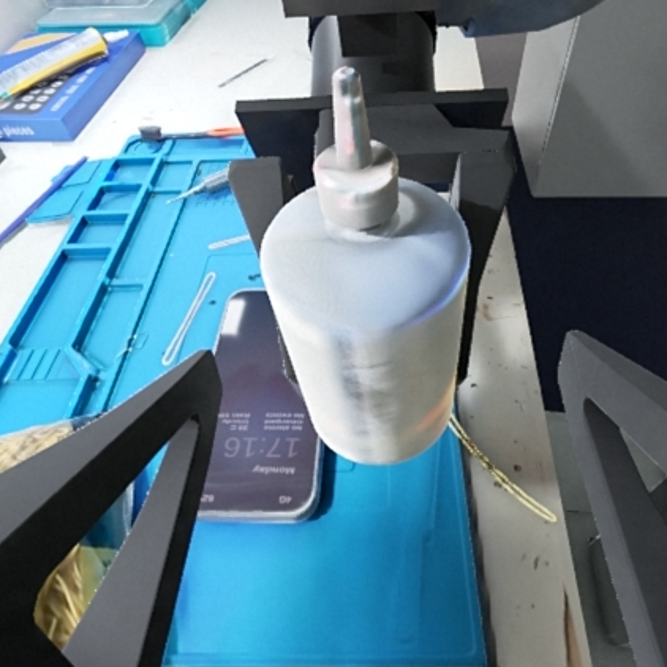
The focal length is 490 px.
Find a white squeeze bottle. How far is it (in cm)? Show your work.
Pixel: (376, 395)
Opposite edges: (283, 333), (462, 313)
Size in pixels = sqrt((462 - 283)^2 + (333 - 313)^2) = 180 px
Real size ≈ 5.1 cm
Depth = focal length * real size / size in pixels = 490 * 5.1 / 180 = 13.9 cm
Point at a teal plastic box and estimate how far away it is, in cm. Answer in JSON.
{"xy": [158, 21], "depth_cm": 63.5}
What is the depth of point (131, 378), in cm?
31.5
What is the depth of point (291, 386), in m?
0.292
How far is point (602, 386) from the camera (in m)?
0.093
